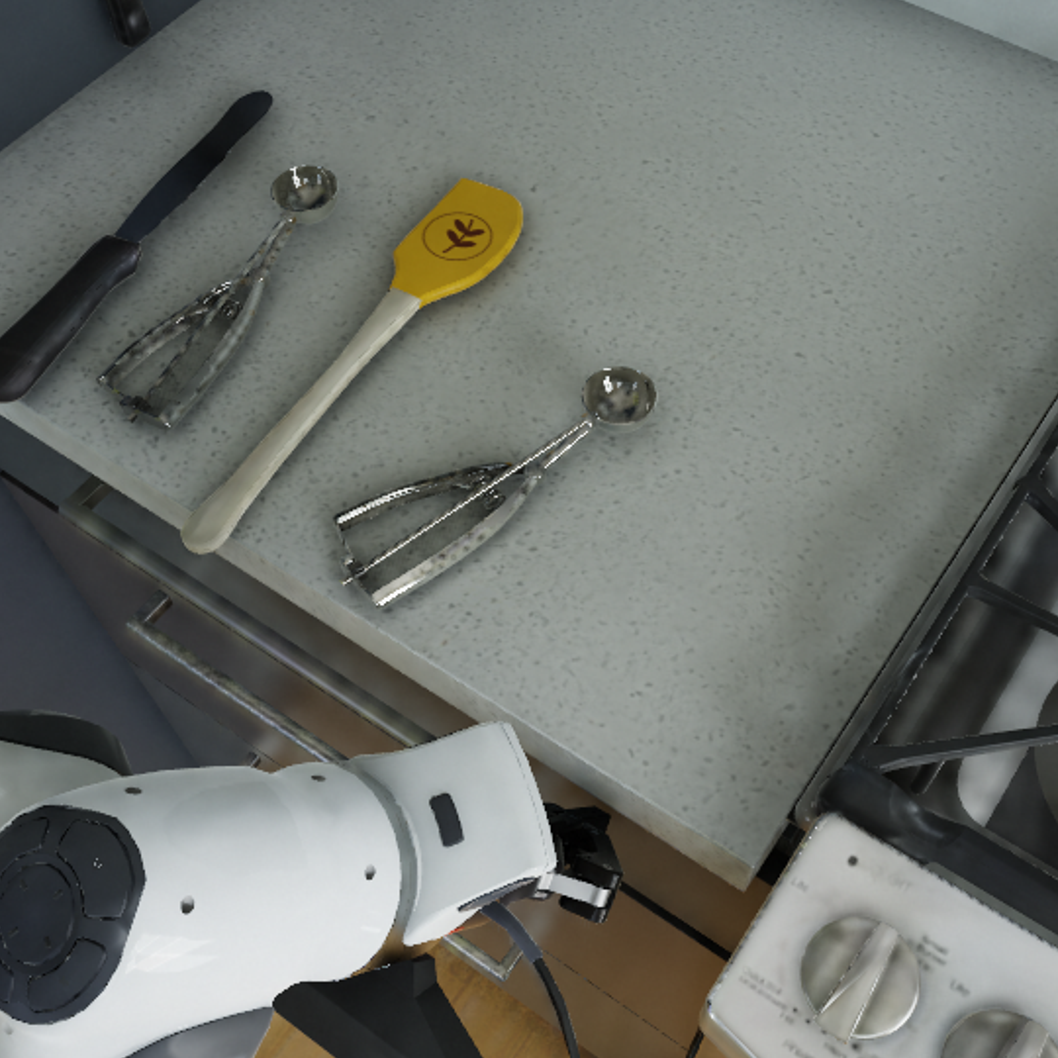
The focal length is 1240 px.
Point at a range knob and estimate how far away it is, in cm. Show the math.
Location: (863, 982)
Edge pixels: (840, 919), (880, 1038)
Apparent size = sqrt((880 - 840)^2 + (1038 - 919)^2) = 126 px
Real size: about 5.2 cm
Depth = focal length * real size / apparent size = 1240 * 5.2 / 126 = 51.2 cm
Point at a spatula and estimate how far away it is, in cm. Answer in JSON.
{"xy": [432, 245], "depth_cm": 76.7}
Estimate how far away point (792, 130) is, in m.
0.832
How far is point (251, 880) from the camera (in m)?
0.415
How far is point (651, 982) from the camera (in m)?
0.939
